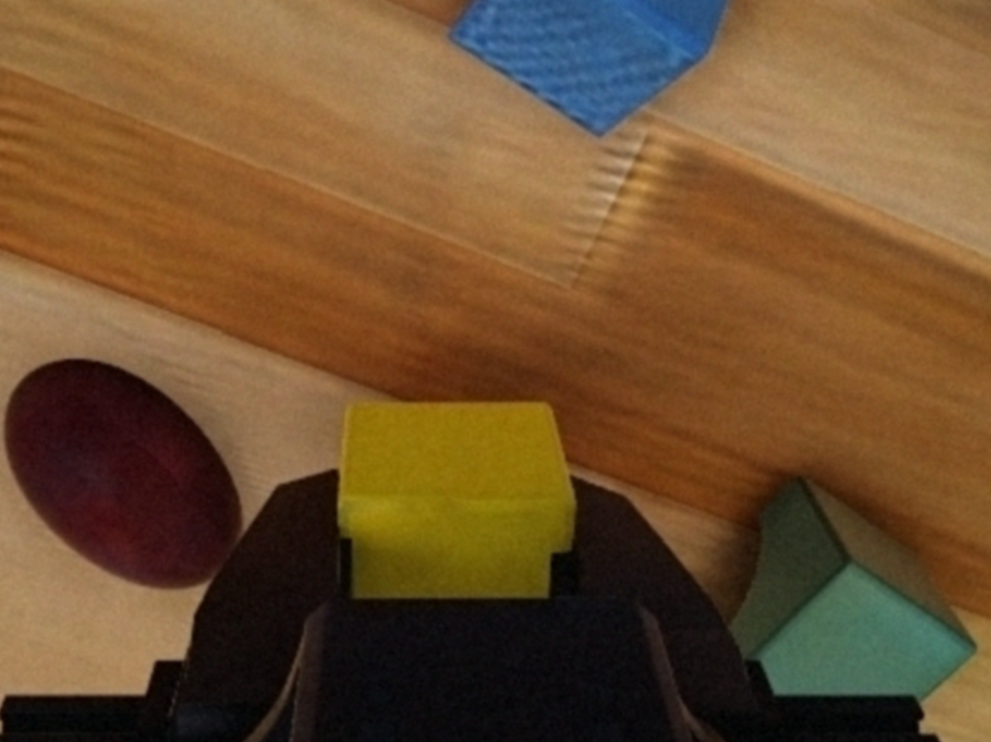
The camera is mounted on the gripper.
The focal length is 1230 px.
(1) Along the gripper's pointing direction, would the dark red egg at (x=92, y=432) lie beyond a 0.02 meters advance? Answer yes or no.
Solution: Yes
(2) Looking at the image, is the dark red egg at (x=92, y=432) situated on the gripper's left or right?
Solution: Left
